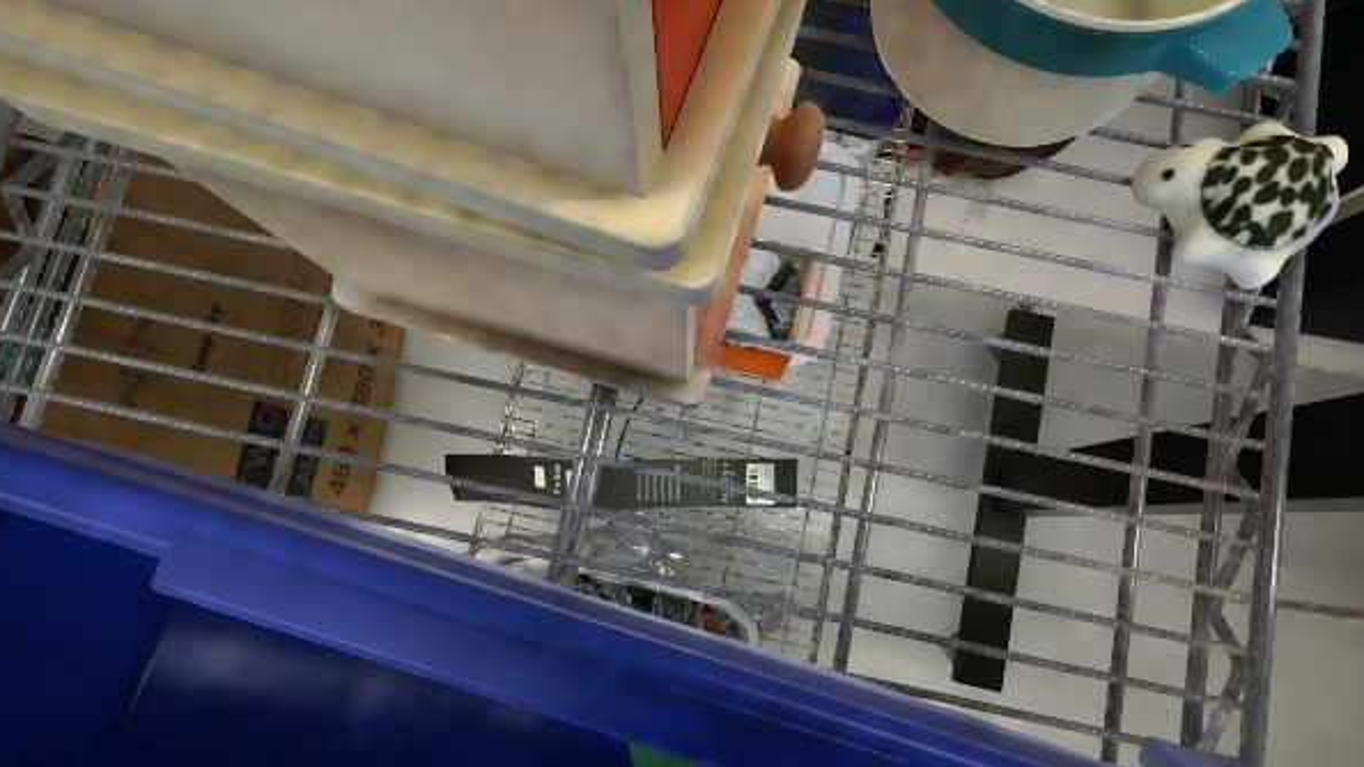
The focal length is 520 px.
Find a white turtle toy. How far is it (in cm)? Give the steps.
Pixel: (1227, 196)
Endpoints: (1232, 142), (1269, 280)
Apparent size = √((1269 − 1232)² + (280 − 142)²) = 143 px
Real size ≈ 5.4 cm
Distance = focal length × real size ÷ apparent size = 520 × 5.4 ÷ 143 = 19.6 cm
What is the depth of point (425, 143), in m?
0.087
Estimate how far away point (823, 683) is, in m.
0.072
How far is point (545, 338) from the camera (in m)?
0.190
